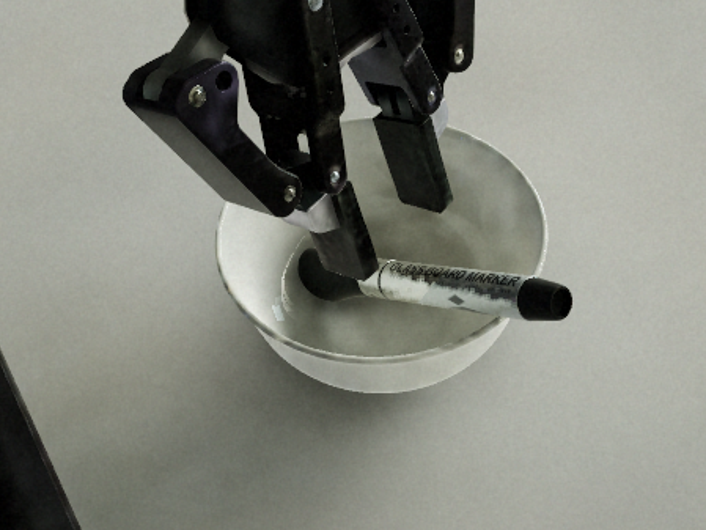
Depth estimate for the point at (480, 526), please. Somewhere near 40.1 cm.
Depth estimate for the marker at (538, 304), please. Somewhere near 35.6 cm.
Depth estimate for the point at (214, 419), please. Somewhere near 43.6 cm.
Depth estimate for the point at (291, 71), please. Somewhere near 32.7 cm.
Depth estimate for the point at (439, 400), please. Somewhere near 43.9 cm.
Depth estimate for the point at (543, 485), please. Somewhere near 41.2 cm.
